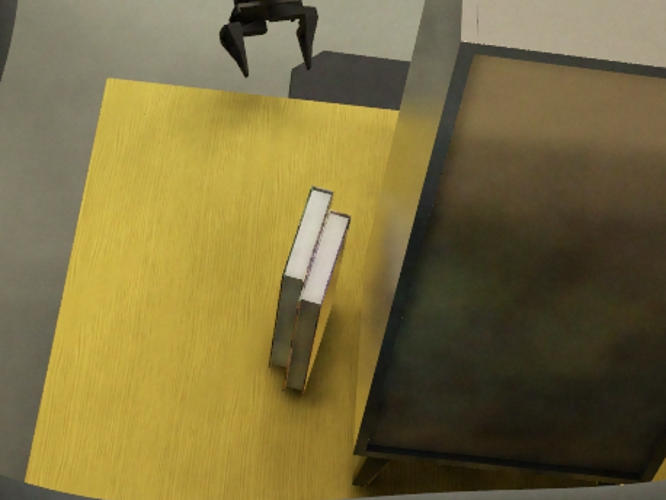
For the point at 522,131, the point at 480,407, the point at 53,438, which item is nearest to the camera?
the point at 522,131

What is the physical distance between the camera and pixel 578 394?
209.4cm

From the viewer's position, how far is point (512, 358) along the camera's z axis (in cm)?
203.4

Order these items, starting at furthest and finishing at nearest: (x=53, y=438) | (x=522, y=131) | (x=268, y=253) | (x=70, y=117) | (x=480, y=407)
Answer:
(x=70, y=117)
(x=268, y=253)
(x=53, y=438)
(x=480, y=407)
(x=522, y=131)

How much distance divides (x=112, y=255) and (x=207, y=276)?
0.146 m

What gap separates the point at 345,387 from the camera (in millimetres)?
2433

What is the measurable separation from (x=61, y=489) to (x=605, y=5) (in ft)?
3.566

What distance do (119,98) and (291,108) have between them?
0.277m

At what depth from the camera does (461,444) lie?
2217 mm

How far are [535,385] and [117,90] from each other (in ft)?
3.143

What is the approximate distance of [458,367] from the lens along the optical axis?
6.752ft

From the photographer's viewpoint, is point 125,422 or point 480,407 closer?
point 480,407

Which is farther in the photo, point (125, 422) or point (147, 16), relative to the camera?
point (147, 16)

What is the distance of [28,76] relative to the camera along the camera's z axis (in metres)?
3.649

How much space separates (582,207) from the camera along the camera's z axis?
5.827 feet

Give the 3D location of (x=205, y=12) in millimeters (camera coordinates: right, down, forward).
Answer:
(-290, -541, 3813)

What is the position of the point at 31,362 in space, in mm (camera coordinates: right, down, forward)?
(-585, 218, 3249)

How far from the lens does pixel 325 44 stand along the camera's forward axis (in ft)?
12.462

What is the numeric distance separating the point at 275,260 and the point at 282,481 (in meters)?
0.371

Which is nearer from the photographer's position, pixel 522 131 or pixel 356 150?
pixel 522 131

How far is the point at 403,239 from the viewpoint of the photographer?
1890mm

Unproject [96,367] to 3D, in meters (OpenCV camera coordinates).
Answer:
(-0.339, 0.168, 2.406)

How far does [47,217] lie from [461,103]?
1.932m
